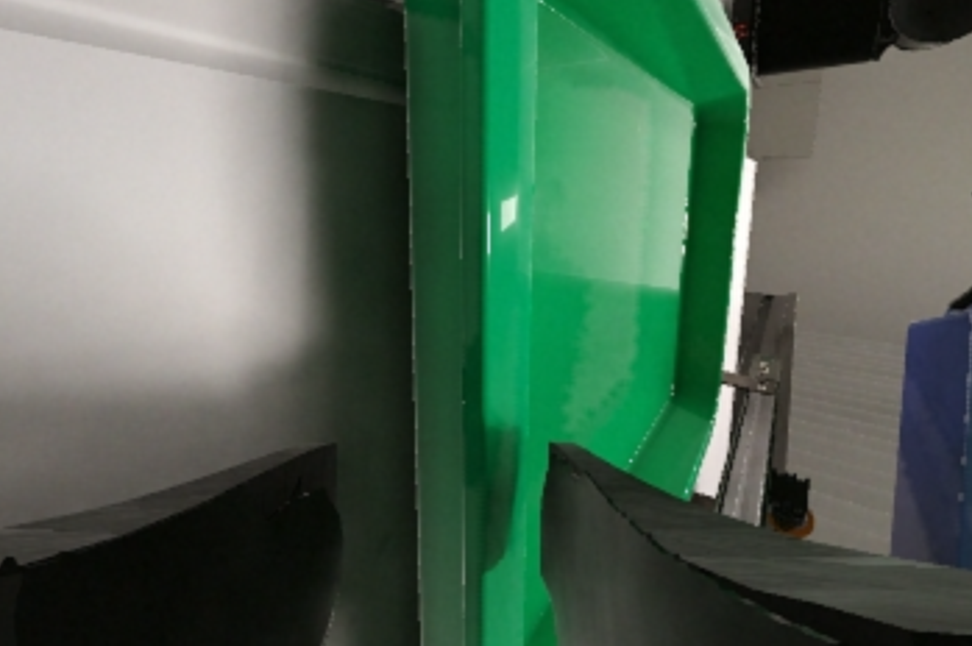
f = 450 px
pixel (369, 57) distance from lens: 8.1 centimetres
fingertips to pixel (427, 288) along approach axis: 1.5 centimetres
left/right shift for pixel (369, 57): 1.5 centimetres to the left
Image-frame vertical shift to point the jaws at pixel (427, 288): up
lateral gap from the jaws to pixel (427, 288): 0.6 centimetres to the left
